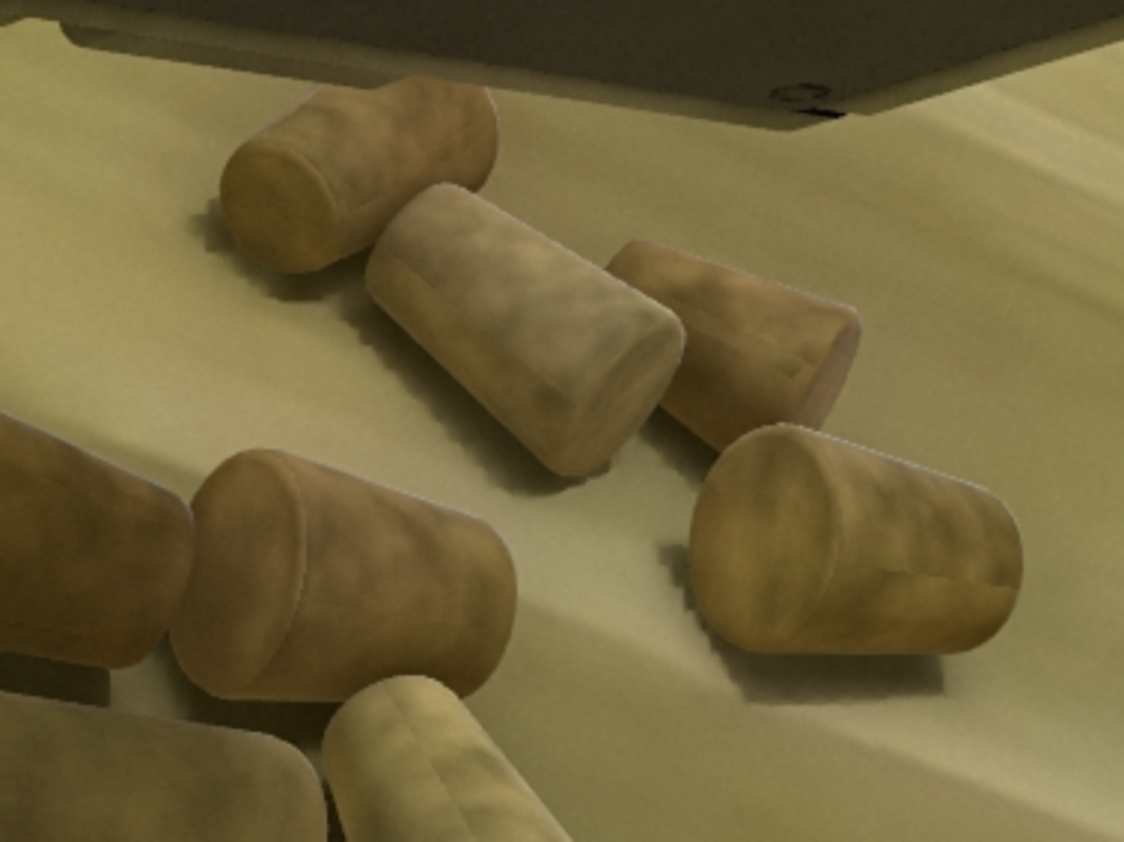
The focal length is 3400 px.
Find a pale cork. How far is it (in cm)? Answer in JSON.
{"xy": [486, 325], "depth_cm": 35.4}
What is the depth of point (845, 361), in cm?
38.2
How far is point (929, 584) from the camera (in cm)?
35.3
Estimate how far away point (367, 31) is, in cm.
21.6
